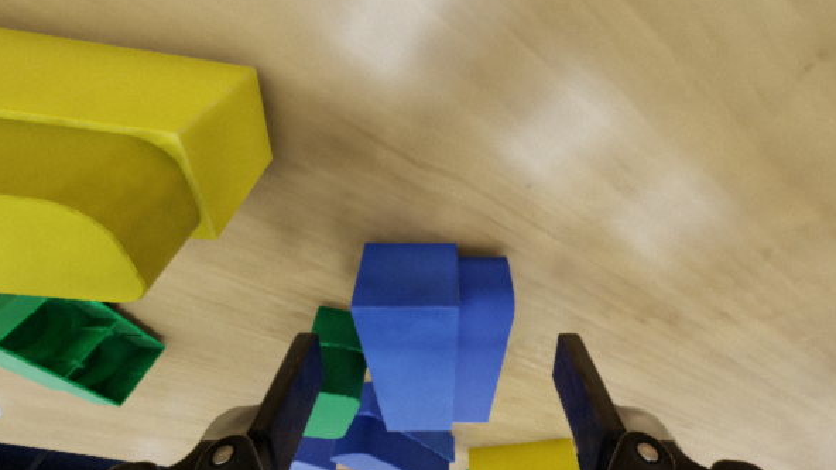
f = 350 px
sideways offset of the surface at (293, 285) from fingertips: 3 in left
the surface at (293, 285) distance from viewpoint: 6 in
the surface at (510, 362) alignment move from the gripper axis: 2 in right, then 3 in down
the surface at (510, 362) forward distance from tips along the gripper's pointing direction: 2 in
